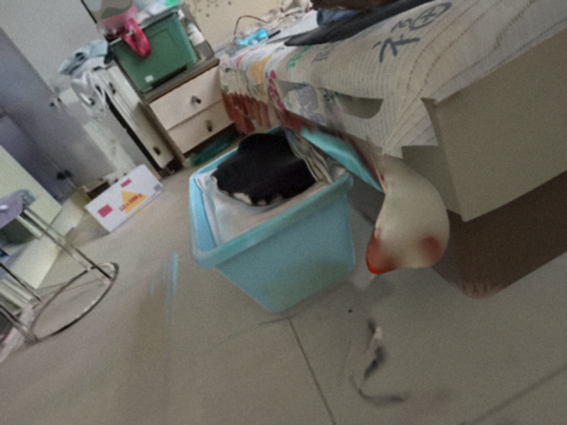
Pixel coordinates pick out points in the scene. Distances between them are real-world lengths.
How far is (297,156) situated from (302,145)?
1.12 inches

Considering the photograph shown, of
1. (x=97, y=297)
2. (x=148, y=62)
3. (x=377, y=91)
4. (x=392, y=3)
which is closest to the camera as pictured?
(x=377, y=91)

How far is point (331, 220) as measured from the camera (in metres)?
0.574

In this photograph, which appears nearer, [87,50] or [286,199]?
[286,199]

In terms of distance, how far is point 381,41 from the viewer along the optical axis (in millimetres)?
390

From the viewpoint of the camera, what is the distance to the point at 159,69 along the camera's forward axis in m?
1.824

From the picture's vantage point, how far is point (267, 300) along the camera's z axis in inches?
25.33

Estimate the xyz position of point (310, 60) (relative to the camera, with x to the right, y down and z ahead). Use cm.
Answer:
(5.0, -28.3, 58.3)

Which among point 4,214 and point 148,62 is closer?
point 4,214

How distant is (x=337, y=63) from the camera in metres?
0.481

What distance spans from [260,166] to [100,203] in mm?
1168

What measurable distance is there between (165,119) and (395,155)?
5.328ft

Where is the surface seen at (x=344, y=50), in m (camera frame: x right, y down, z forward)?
(0.092, -0.245, 0.475)

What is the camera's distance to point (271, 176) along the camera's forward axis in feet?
2.254

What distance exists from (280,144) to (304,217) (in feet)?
1.168

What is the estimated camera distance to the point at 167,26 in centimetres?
174.6

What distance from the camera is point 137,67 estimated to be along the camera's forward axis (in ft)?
5.867
